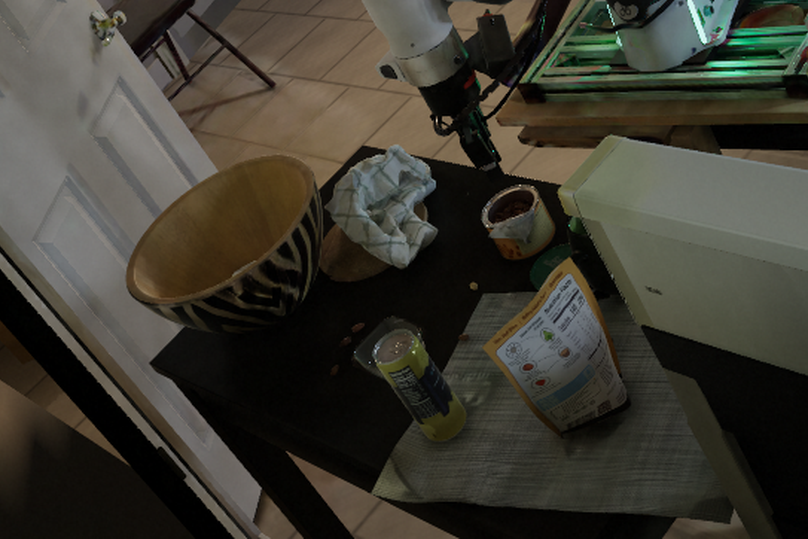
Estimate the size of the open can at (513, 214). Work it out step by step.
Real size ≈ 10.3 cm
Edges: (501, 191), (534, 254)
Size in the image = √((534 − 501)² + (254 − 191)²) = 71 px
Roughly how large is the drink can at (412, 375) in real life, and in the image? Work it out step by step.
Real size ≈ 14.9 cm
Edges: (385, 335), (454, 436)
Size in the image = √((454 − 385)² + (436 − 335)²) = 122 px
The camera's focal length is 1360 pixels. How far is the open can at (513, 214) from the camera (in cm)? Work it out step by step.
Depth = focal length × real size / size in the image = 1360 × 10.3 / 71 = 197.3 cm
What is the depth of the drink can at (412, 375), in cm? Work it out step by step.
Depth = focal length × real size / size in the image = 1360 × 14.9 / 122 = 166.1 cm
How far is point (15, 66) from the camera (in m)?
2.555
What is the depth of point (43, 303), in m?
2.322
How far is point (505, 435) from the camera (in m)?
1.605
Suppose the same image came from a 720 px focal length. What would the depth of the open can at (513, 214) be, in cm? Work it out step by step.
Depth = focal length × real size / size in the image = 720 × 10.3 / 71 = 104.5 cm
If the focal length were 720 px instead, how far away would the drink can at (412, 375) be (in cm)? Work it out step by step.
Depth = focal length × real size / size in the image = 720 × 14.9 / 122 = 87.9 cm
